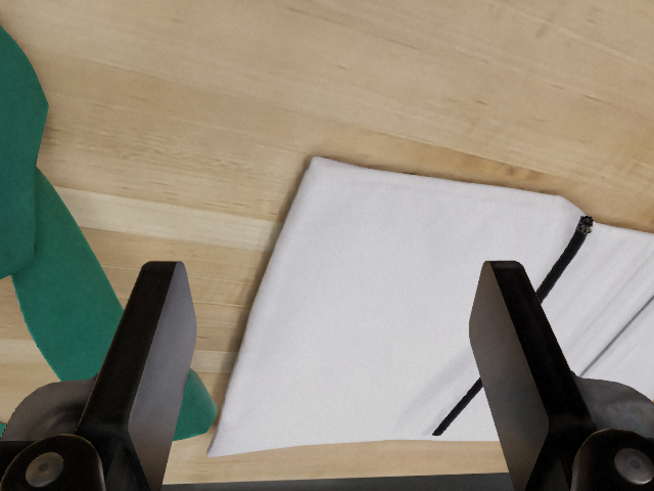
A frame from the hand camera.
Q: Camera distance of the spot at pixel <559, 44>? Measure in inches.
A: roughly 12.9 inches
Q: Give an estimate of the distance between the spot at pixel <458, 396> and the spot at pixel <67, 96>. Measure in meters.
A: roughly 0.412 meters
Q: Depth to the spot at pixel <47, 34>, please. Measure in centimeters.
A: roughly 25.9 centimeters
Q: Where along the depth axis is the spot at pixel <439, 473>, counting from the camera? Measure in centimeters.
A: roughly 67.5 centimeters
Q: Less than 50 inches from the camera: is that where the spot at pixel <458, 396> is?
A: yes
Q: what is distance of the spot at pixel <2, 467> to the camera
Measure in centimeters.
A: roughly 7.4 centimeters
